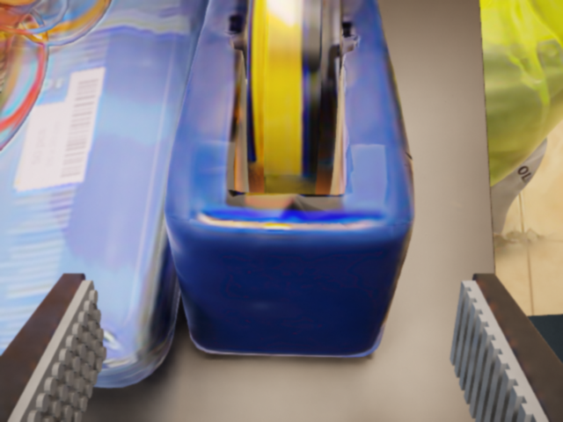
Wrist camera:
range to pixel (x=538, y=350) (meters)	0.113
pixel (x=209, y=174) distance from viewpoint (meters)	0.159
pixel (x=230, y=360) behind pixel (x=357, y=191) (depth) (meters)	0.078
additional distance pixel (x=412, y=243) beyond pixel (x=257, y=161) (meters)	0.073
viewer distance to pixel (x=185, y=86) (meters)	0.207
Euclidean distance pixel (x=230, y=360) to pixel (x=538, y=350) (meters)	0.144
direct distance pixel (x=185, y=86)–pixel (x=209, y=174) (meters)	0.060
